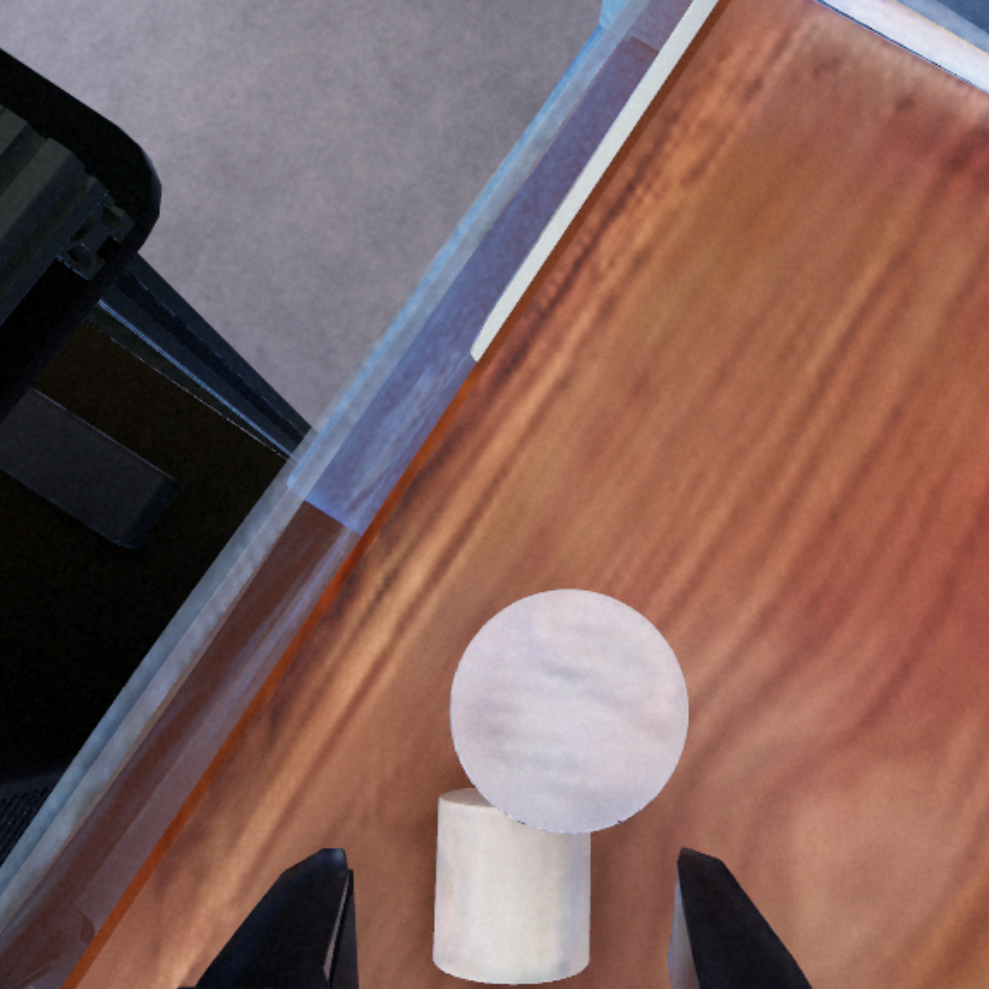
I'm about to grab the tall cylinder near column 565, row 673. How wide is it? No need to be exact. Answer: Around 3 cm
